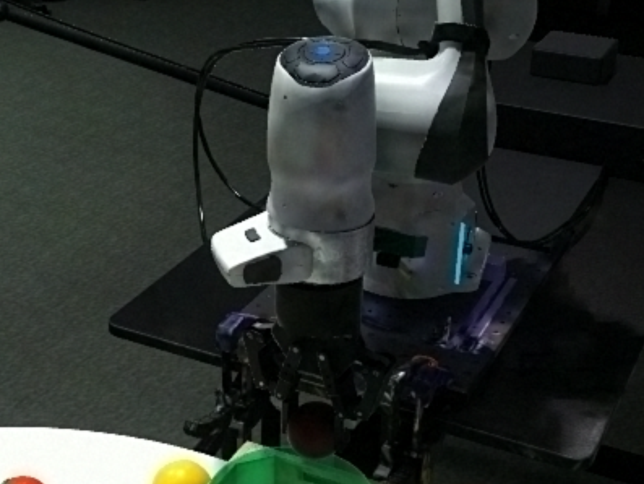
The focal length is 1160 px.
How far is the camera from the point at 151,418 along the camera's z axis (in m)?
2.539

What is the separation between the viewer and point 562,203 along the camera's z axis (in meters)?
1.697

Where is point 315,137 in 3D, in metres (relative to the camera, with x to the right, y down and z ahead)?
(-0.005, -0.078, 0.872)

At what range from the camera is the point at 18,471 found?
1.187m

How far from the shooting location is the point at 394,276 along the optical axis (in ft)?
4.453

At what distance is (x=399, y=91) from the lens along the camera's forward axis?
94.6 centimetres

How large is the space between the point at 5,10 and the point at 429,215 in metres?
0.683

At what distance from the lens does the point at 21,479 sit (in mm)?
1109

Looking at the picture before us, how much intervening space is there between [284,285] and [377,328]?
17.73 inches

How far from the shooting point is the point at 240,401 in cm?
132.8

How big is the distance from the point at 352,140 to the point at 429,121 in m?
0.088

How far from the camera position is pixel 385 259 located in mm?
1015

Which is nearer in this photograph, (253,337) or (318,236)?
(318,236)

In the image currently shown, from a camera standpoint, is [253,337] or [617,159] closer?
[253,337]

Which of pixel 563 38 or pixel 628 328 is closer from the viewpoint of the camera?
pixel 628 328

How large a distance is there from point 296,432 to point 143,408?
1.607m

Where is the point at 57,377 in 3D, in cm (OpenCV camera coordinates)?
(-61.7, 31.6, 267.9)

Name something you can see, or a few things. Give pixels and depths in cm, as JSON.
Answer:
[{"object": "dark red fruit", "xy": [304, 440], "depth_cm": 101.9}]
